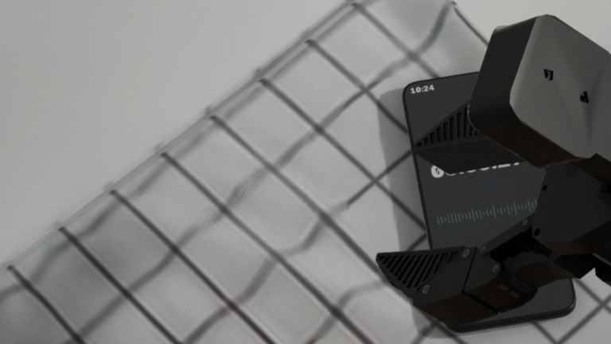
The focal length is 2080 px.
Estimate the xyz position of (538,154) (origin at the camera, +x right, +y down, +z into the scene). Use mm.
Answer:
(93, -7, 830)

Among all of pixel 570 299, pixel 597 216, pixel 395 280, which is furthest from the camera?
pixel 570 299

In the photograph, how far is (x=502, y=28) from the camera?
0.837m

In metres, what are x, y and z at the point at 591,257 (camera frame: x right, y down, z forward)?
(0.127, 0.038, 0.925)

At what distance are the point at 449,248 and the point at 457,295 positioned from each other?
0.029 m

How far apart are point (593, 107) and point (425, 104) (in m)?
0.382

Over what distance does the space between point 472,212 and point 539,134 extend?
14.30 inches

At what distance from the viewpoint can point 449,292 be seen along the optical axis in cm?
96.9

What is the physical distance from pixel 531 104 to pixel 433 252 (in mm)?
196

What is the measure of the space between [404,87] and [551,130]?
403 mm

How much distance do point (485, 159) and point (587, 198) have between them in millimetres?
137

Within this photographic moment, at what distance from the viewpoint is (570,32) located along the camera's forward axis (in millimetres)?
826

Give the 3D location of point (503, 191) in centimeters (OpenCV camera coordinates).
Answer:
(11.2, 1.1, 117.8)

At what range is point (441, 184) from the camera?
1183 millimetres

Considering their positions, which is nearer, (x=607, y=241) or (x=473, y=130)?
(x=607, y=241)

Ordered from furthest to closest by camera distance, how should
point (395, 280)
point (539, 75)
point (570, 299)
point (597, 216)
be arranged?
point (570, 299)
point (395, 280)
point (597, 216)
point (539, 75)

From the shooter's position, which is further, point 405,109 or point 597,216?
point 405,109

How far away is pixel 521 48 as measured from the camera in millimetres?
815

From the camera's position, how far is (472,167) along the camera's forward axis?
104.3cm

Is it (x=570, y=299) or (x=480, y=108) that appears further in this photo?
(x=570, y=299)

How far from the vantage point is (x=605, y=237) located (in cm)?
88.8

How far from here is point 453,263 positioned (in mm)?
977

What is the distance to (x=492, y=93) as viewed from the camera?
817mm
